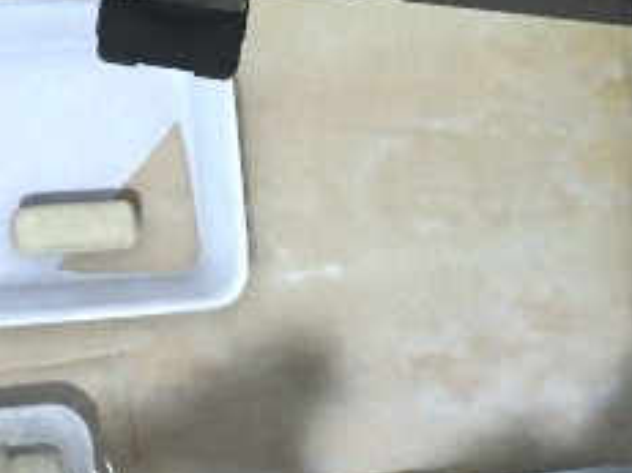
sensor-to-point at 425,269 distance:
104.5cm
the point at 283,53 camera range:
105.1cm
the point at 430,184 z-depth:
105.3cm
camera-to-point at 592,334 distance:
105.4cm
distance the point at 627,321 to the point at 168,110:
27.6cm
depth reading for the point at 255,195:
103.6cm
the point at 168,110 depth value:
103.5cm
